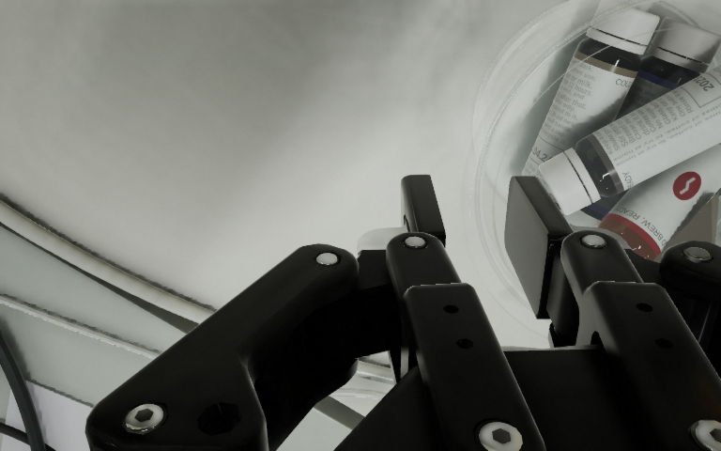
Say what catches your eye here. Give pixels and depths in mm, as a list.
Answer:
- grey power cord (108, 273): 292 mm

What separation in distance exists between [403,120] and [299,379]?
161 millimetres

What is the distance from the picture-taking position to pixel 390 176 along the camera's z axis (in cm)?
27.4

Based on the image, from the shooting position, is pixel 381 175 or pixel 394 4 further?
pixel 381 175

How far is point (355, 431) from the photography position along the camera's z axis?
0.09 meters

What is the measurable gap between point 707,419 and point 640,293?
0.03 m

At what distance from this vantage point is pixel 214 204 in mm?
283

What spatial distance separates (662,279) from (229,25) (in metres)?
0.19

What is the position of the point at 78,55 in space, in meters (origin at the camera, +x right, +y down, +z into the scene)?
(-0.115, -0.069, 0.256)

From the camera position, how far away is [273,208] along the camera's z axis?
0.927 feet

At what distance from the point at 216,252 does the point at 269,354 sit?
0.20 m

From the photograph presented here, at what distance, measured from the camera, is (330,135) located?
0.27 meters

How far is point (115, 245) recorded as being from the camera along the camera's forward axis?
0.29 m

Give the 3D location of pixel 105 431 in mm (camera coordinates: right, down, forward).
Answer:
(-33, 27, 81)

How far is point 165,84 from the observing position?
10.23 inches

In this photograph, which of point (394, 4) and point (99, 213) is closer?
point (394, 4)

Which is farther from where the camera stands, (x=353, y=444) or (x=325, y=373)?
(x=325, y=373)

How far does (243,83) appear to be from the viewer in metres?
0.26
